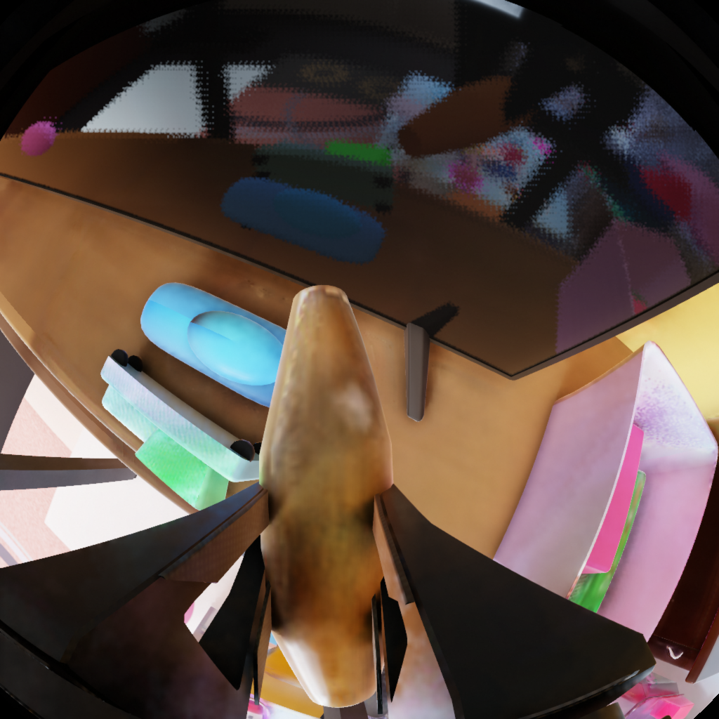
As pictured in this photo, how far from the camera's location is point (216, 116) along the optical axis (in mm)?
103

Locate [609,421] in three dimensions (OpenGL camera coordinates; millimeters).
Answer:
(151, -38, -163)

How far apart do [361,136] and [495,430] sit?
0.213 meters

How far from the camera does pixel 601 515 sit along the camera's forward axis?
0.129 metres

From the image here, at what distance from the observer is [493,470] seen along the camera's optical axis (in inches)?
8.91

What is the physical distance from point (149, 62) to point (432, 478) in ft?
0.912

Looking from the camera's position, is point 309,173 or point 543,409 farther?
point 543,409

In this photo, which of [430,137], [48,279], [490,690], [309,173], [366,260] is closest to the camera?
[490,690]

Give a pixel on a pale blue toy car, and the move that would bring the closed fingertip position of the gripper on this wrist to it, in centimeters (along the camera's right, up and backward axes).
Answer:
[248,357], offset (-5.3, 4.1, -9.3)

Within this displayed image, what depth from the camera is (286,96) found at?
0.289 ft

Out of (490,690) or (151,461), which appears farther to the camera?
(151,461)

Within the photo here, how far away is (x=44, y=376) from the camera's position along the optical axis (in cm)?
32.3

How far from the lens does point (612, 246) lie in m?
0.090

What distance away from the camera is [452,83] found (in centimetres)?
6.7

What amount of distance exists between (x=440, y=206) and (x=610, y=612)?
31.9 cm

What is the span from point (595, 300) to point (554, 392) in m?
0.157

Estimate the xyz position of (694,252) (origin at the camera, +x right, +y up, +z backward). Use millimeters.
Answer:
(113, 36, -69)

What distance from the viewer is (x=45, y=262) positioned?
0.710 ft
